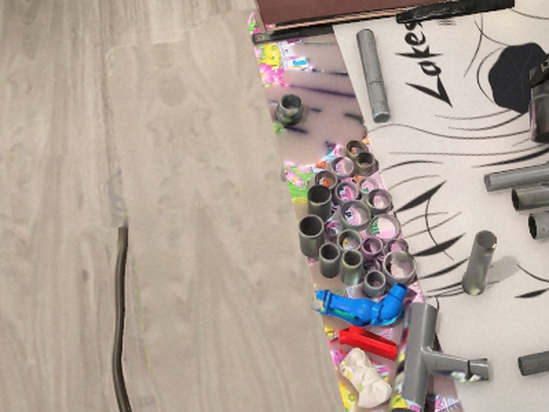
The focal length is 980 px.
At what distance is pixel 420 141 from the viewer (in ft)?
3.621

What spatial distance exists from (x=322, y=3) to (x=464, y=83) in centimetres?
20.5

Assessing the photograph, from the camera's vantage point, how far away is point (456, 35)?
3.883 feet

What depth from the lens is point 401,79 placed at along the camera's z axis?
1151 millimetres

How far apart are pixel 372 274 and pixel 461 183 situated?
0.157 m

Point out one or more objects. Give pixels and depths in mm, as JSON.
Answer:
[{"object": "white cloth wad", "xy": [354, 371], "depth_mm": 951}, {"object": "black wrapped rod", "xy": [483, 4], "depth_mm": 1196}, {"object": "long maroon slab", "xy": [302, 4], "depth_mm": 1208}]

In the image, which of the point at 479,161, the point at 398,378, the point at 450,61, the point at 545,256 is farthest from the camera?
the point at 450,61

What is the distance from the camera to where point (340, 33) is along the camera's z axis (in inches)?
46.92

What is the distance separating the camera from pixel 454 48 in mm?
1172

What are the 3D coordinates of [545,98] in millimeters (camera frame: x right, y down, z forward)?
(292, -116, 1048)

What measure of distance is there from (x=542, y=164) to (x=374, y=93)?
0.205 m

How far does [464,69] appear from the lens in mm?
1155

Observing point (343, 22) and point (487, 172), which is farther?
point (343, 22)

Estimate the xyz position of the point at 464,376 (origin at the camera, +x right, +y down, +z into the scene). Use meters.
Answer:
(0.182, 0.164, 0.937)

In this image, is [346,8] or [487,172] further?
[346,8]

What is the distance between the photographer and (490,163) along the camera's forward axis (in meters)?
1.084

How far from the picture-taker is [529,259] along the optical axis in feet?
3.344

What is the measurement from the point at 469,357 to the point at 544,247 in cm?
15.2
